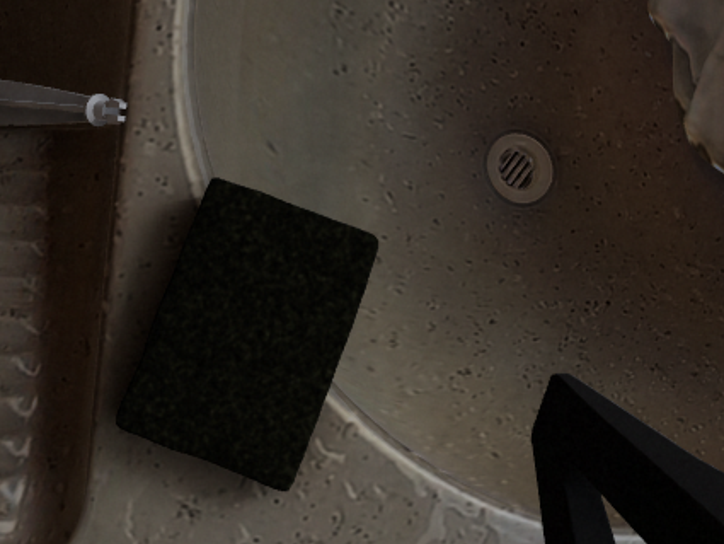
### Distance from camera to the spot at pixel (43, 62) minus distance to the spot at pixel (319, 328): what is it, in cm?
20.6 centimetres

### How much distance lies between the spot at pixel (321, 104) and the spot at pixel (300, 52), point to point, in cm?
4.1 centimetres

### What's the as-the-crow-flies distance from the spot at pixel (11, 466) to the spot at pixel (43, 62), in cm?
32.1 centimetres

### How far away from the viewer does the spot at pixel (208, 312) sit, in cm?
29.1 centimetres

### I'd like to know which is nearer the camera: the spot at pixel (300, 52) or the spot at pixel (11, 466).
The spot at pixel (11, 466)

### how far away is the spot at pixel (666, 478) from the camera in this shot
(Unit: cm)
8.1 centimetres

### Looking at this photo, what's the depth of the spot at pixel (321, 104), in cm?
50.6 centimetres

